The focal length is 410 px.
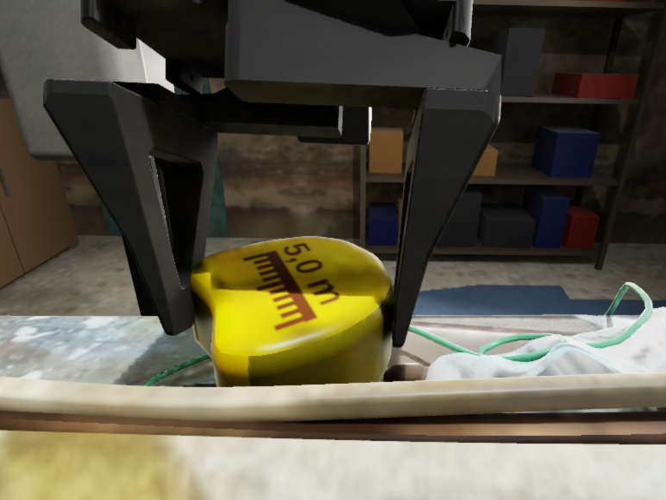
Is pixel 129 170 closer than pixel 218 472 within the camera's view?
No

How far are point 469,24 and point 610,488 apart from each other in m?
0.108

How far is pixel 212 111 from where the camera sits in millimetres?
156

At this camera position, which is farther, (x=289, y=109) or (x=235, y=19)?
(x=289, y=109)

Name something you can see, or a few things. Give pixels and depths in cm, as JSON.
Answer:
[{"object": "green wire", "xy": [520, 336], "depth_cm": 18.3}]

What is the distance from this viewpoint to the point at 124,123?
0.377ft

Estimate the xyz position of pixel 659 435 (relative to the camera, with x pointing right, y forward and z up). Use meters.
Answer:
(0.072, 0.084, -0.041)

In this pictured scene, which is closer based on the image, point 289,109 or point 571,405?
point 571,405

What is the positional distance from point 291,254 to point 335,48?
7.9cm

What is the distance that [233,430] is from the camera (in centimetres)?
9.3

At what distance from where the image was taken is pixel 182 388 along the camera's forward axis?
0.321 feet

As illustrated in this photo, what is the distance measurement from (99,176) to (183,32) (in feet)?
0.169

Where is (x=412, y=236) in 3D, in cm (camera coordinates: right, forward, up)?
(2.3, 11.5, 0.4)

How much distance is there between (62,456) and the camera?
8.7cm

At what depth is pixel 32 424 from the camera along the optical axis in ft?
0.317

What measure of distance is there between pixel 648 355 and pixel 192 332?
22.3 cm

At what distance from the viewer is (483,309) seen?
1.958 meters

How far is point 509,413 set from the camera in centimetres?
9.2
